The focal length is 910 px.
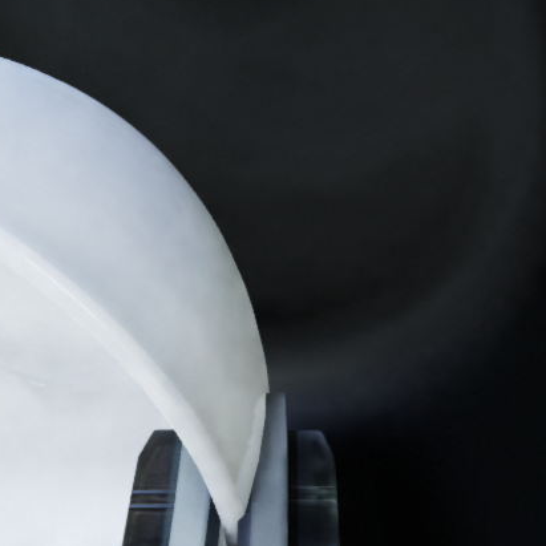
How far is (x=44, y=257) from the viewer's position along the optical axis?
10.3 centimetres

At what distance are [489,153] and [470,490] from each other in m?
0.093

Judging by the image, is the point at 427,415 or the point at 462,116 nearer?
the point at 462,116

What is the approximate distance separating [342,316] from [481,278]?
49 mm

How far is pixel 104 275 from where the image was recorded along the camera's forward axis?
4.25 inches

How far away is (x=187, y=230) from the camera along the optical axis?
13.1cm

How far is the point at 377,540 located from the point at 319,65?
5.30 inches

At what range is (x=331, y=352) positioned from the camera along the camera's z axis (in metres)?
0.302

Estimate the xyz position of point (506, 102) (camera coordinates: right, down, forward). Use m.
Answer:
(0.063, -0.046, 0.243)

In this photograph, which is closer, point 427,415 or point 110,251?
point 110,251

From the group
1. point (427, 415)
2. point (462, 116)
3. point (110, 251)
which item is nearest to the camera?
point (110, 251)

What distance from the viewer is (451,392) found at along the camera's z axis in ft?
0.916

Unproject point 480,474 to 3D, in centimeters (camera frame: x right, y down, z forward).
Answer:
(5.7, 5.6, 24.9)

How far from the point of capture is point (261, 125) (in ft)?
0.859

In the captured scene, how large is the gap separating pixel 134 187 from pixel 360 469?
182 mm

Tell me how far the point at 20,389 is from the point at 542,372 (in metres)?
0.139

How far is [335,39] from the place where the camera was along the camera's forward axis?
0.797 feet

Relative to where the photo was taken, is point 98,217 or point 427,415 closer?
point 98,217

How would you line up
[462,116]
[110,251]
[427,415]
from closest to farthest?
[110,251]
[462,116]
[427,415]

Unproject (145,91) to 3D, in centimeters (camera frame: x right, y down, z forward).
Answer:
(-3.7, -5.3, 26.3)

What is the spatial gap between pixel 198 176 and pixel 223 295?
5.85 inches

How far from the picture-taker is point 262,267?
29.1cm

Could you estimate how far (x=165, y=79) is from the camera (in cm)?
25.9
